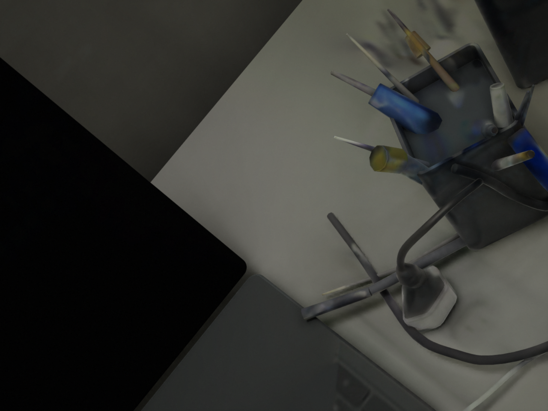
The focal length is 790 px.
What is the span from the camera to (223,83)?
0.807 m

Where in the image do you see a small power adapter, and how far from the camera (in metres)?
(429, 304), 0.506 metres

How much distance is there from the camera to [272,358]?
55.4cm

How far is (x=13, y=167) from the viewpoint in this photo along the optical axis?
0.525 meters

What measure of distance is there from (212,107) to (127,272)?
285 mm

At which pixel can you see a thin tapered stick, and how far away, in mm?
[381, 67], 506 mm

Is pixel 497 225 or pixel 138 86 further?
pixel 138 86

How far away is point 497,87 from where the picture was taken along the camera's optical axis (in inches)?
17.38

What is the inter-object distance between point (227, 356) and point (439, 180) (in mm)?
211

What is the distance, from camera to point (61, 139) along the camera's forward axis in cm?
53.4

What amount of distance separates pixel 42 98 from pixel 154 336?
0.634ft

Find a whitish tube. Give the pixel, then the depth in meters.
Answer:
(502, 110), 0.446 meters

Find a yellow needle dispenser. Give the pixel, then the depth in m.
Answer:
[383,154], 0.449 m

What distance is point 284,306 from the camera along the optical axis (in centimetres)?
57.3

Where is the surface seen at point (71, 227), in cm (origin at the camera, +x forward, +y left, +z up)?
(54.9, 14.1, -1.5)

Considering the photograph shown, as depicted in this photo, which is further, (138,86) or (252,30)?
(252,30)

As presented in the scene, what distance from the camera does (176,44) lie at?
2.484 ft

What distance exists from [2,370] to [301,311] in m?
0.213

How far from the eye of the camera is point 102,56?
2.350 feet

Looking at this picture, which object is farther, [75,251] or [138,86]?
[138,86]

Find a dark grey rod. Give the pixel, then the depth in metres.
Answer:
[351,299], 0.540 metres

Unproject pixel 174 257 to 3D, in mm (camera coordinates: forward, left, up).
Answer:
(584, 74, -38)
